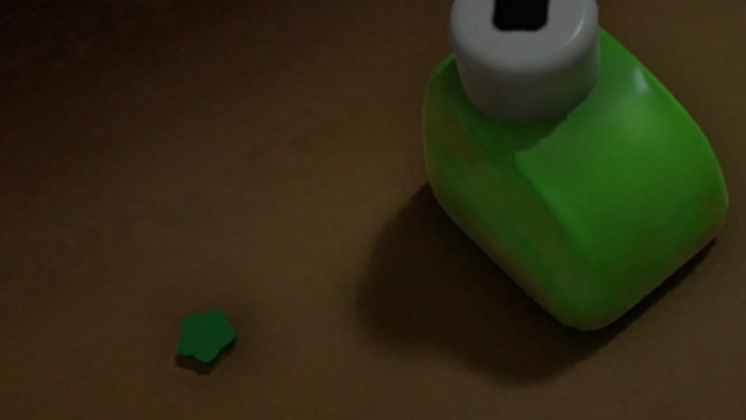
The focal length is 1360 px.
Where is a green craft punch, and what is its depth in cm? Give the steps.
Position in the image: (623, 152)
Edge pixels: (448, 14), (661, 281)
Apparent size = sqrt((661 - 448)^2 + (281 - 14)^2) = 342 px
True size ≈ 3.8 cm
Distance from the camera = focal length * true size / apparent size = 1360 * 3.8 / 342 = 15.1 cm
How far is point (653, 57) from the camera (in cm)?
17.4
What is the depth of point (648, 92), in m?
0.145
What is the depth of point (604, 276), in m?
0.146
